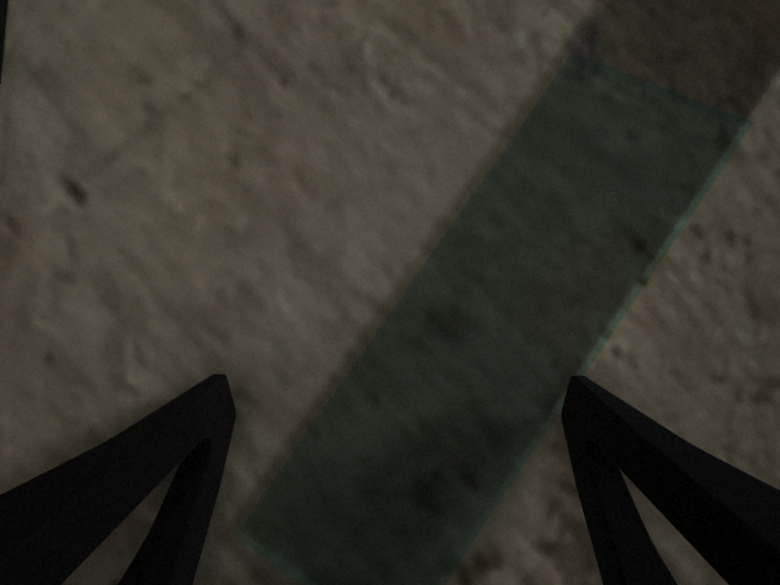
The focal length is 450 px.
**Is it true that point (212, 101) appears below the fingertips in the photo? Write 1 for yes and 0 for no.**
0.

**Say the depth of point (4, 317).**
115 mm.

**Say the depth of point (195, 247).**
117 mm.

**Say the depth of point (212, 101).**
119 mm.

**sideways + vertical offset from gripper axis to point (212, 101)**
Left: 49 mm, then up: 60 mm.

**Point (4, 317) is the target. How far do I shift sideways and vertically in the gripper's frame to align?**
Left: 100 mm, then up: 13 mm.

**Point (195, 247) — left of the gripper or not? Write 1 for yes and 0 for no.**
1

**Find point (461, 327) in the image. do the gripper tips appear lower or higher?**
Lower.

